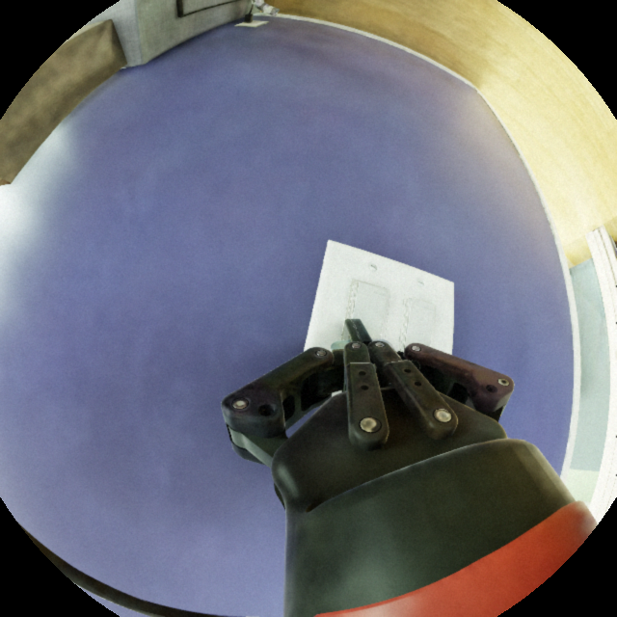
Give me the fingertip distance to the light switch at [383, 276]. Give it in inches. 2.3
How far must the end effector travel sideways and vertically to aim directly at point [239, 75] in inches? left by 5.3, then up by 13.1
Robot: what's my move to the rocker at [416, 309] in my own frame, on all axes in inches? right by 2.3, then up by 0.3, then forward by 0.9
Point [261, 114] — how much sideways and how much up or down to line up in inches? left by 3.3, then up by 8.5
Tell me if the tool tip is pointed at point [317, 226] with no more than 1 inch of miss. No.
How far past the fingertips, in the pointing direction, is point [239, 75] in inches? 8.8
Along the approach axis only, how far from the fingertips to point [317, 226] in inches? 2.4
